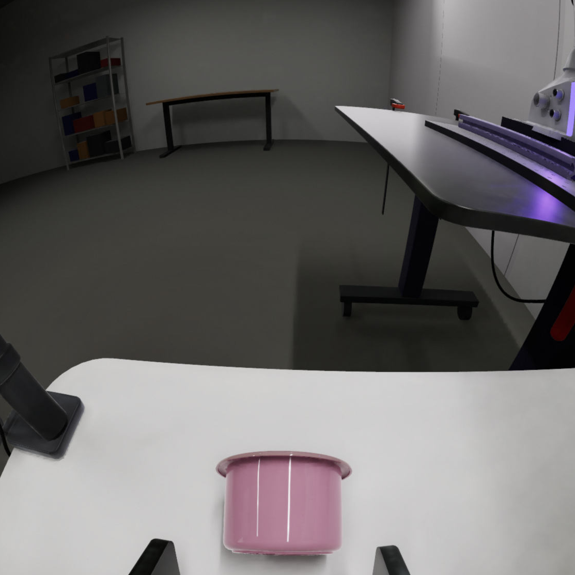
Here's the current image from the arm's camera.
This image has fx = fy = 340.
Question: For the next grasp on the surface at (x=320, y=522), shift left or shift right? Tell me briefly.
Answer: Right, I think.

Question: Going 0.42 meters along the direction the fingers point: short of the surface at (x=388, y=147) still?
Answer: no

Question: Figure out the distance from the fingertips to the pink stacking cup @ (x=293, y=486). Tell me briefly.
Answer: approx 0.027 meters

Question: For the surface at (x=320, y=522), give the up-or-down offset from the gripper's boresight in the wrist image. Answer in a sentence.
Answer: It's 0.010 meters up.

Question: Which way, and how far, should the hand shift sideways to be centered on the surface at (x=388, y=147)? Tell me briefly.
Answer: Roughly 0.109 meters to the right for the surface at (x=388, y=147).

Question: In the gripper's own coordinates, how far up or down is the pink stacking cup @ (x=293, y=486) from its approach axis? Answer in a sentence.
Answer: In the end effector's frame, the vertical correction needed to align with the pink stacking cup @ (x=293, y=486) is 0.023 meters up.

